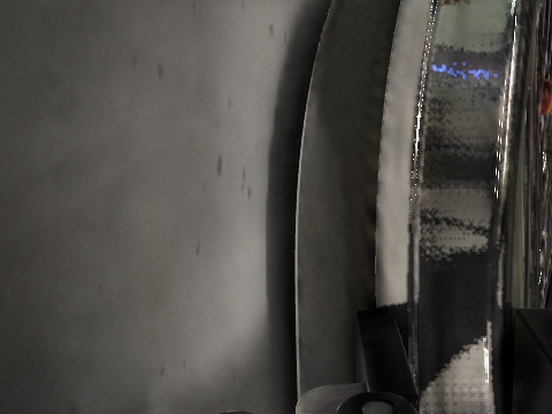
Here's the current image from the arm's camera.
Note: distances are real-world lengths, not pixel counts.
| the spot at pixel [538, 327] to the spot at pixel [47, 18] straight line | 100 millimetres |
| the spot at pixel [174, 323] depth estimate | 143 millimetres |
| camera-to-spot at pixel [415, 225] distance | 153 millimetres |
| greater camera distance (the spot at pixel [47, 18], the spot at pixel [538, 327]) | the spot at pixel [538, 327] |
| the spot at pixel [108, 182] camera depth | 122 millimetres |
